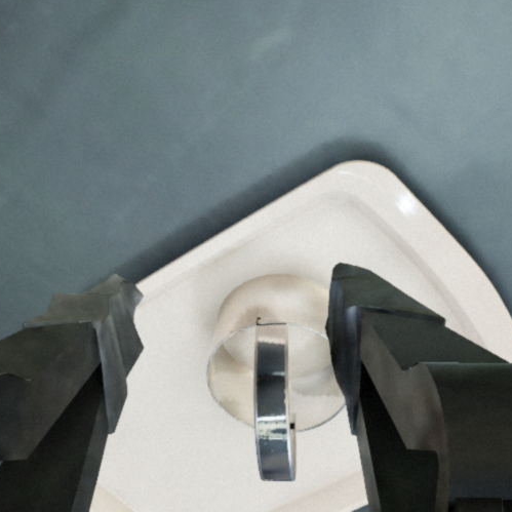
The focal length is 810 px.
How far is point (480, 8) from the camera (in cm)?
27.3
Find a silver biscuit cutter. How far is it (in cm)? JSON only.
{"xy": [245, 393], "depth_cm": 33.7}
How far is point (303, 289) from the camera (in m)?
0.318
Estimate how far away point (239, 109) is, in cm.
29.6
